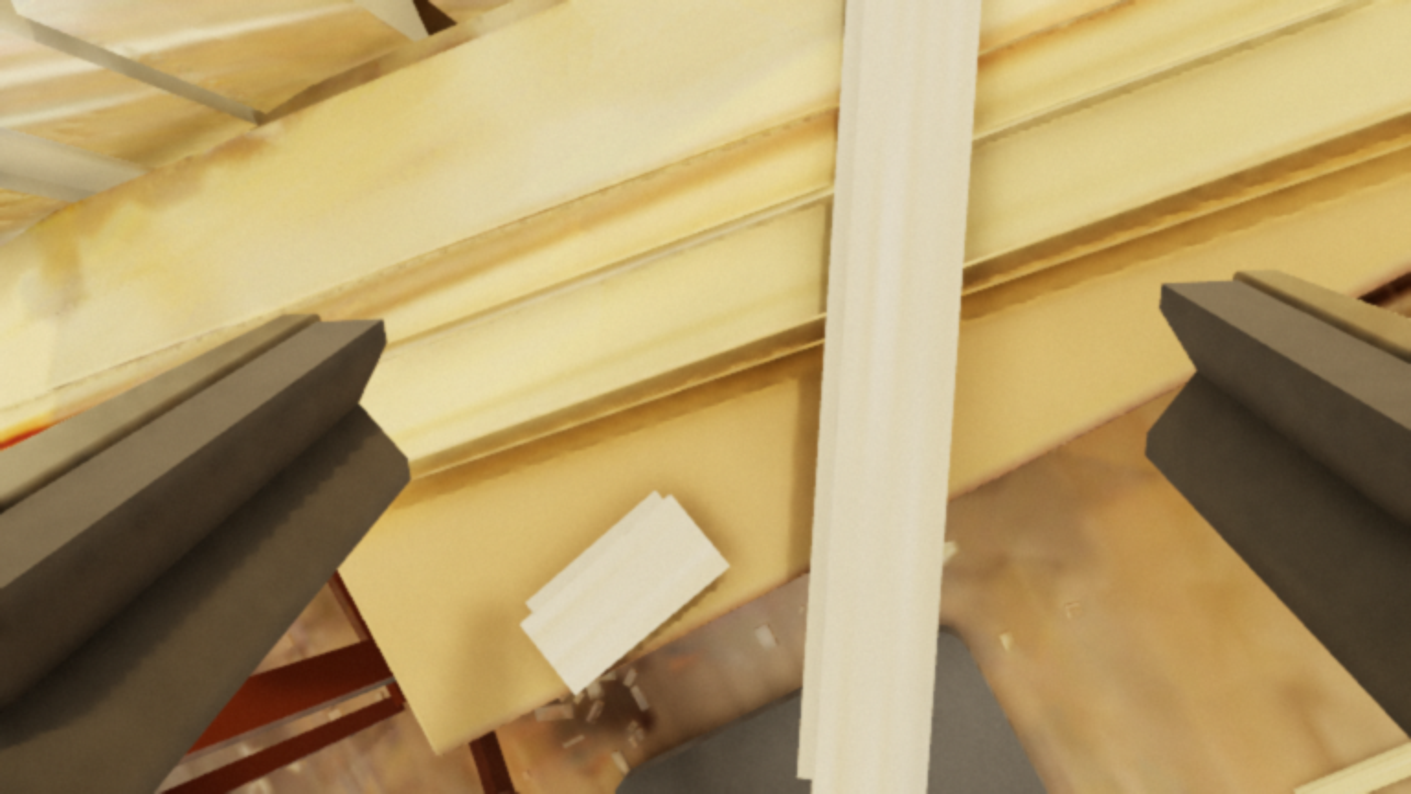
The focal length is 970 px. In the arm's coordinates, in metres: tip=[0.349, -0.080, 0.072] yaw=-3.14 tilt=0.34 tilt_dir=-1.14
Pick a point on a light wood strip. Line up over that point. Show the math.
Light wood strip: at (884, 298)
Spot straight below the gripper: (833, 349)
Offset right in the picture ≈ 0.013 m
Offset up in the picture ≈ 0.008 m
Picture right, in the arm's axes = (cos(yaw), sin(yaw)) = (cos(-3.14), sin(-3.14)) = (-1.000, -0.002)
Picture up, in the arm's axes = (-sin(yaw), cos(yaw)) = (0.002, -1.000)
Move = offset right × picture right + offset up × picture up = 0.013 × (-1.000, -0.002) + 0.008 × (0.002, -1.000) = (-0.013, -0.008) m
Target = tip + move = (0.349, -0.080) + (-0.013, -0.008) = (0.336, -0.088) m
Distance to move = √((-0.013)² + (-0.008)²) = 0.015 m
Lined up before moving (within 0.02 m)? 0.015 < 0.02, so yes
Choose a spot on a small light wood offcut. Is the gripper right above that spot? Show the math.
Small light wood offcut: at (664, 561)
Spot straight below the gripper: (833, 349)
Offset right in the picture ≈ -0.039 m
Offset up in the picture ≈ -0.047 m
Picture right, in the arm's axes = (cos(yaw), sin(yaw)) = (cos(-3.14), sin(-3.14)) = (-1.000, -0.002)
Picture up, in the arm's axes = (-sin(yaw), cos(yaw)) = (0.002, -1.000)
Move = offset right × picture right + offset up × picture up = -0.039 × (-1.000, -0.002) + (-0.047) × (0.002, -1.000) = (0.039, 0.047) m
Target = tip + move = (0.349, -0.080) + (0.039, 0.047) = (0.388, -0.033) m
Distance to move = √(0.039² + 0.047²) = 0.061 m
Lined up (within 0.02 m)? 0.061 ≥ 0.02, so no
